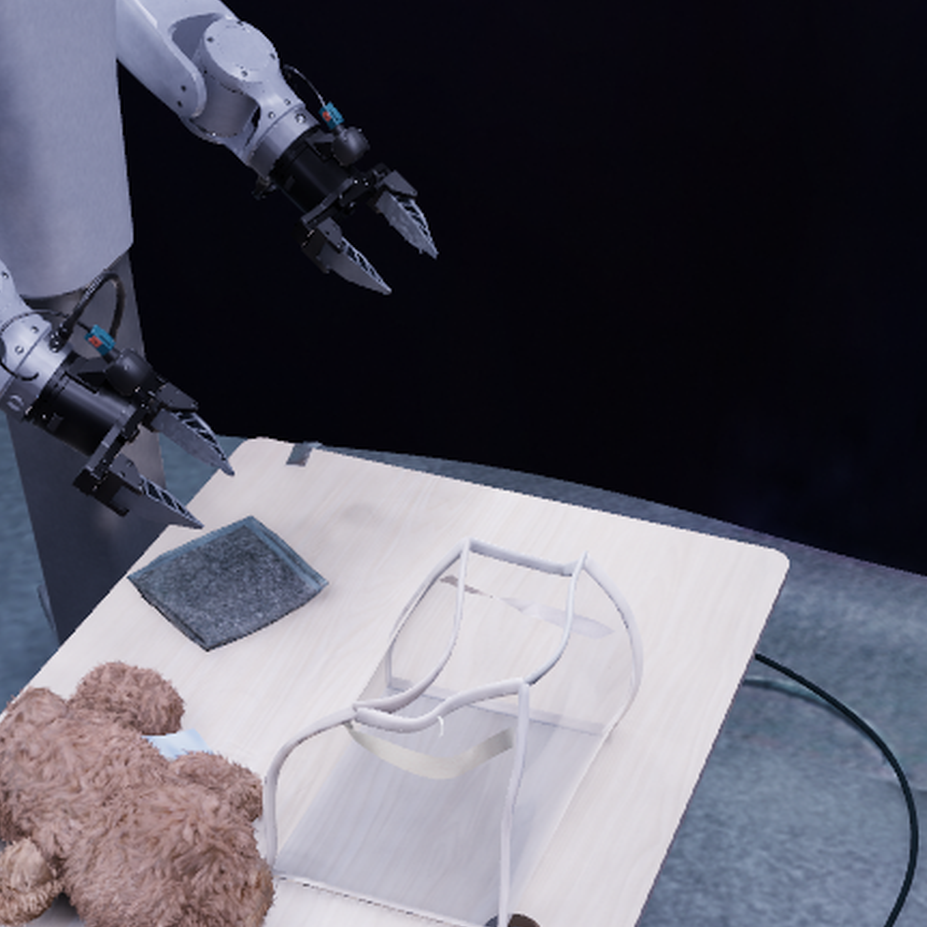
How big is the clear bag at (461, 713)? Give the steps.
Real size ≈ 32.1 cm
Endpoints: (360, 900), (546, 559)
Size in the image = √((546 − 360)² + (900 − 559)²) = 388 px
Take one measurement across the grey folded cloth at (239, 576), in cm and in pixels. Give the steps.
Real size ≈ 14.9 cm
Endpoints: (163, 615), (293, 550)
Size in the image = √((293 − 163)² + (615 − 550)²) = 145 px
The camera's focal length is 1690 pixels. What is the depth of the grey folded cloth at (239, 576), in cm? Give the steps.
Depth = focal length × real size / size in the image = 1690 × 14.9 / 145 = 173.7 cm
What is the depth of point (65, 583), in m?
1.759
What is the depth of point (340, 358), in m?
2.779
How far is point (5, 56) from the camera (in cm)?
134.1
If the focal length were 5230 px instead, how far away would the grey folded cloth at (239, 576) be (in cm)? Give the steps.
Depth = focal length × real size / size in the image = 5230 × 14.9 / 145 = 537.4 cm
